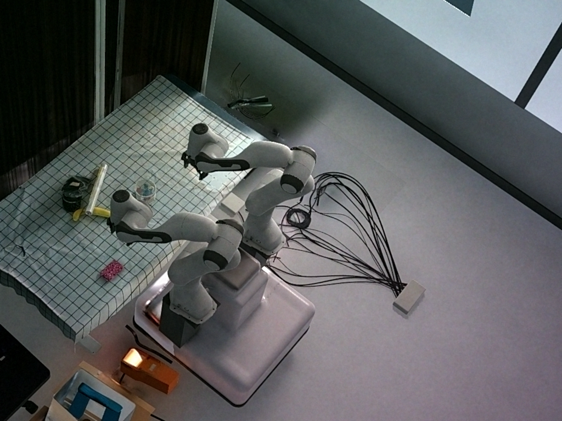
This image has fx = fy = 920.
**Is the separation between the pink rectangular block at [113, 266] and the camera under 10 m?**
yes

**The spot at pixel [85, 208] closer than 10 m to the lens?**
yes

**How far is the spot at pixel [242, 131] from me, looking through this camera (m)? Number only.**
4.76

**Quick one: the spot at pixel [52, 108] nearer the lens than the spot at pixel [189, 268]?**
no

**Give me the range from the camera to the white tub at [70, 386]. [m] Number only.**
4.40

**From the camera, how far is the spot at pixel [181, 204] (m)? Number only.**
4.45

